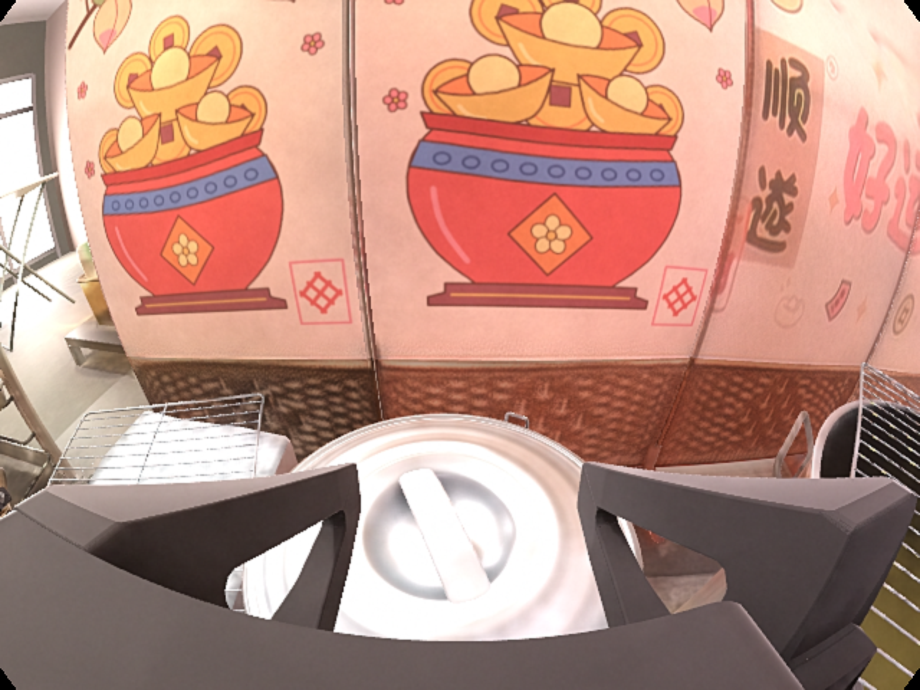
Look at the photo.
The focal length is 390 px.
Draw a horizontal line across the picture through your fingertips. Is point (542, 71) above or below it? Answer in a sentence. Point (542, 71) appears above the fingertips in the picture.
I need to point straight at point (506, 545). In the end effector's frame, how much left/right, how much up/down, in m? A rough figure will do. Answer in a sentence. To line the gripper up with point (506, 545) in its own frame, it should move 0.03 metres to the right and 0.13 metres down.
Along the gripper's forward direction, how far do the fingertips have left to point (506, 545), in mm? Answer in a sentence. The forward offset of point (506, 545) from the gripper's fingertips along the tool axis is 137 millimetres.
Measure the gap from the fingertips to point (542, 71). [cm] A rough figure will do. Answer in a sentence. The distance from the fingertips to point (542, 71) is 43 centimetres.
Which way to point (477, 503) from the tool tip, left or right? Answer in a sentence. To bring the tool in line with point (477, 503), nudge it right.
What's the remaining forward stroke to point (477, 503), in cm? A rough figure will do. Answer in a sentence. The forward distance from the fingertips along the gripper's pointing direction to point (477, 503) is 18 centimetres.
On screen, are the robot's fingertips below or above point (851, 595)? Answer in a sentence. In the photo, the robot's fingertips are above point (851, 595).
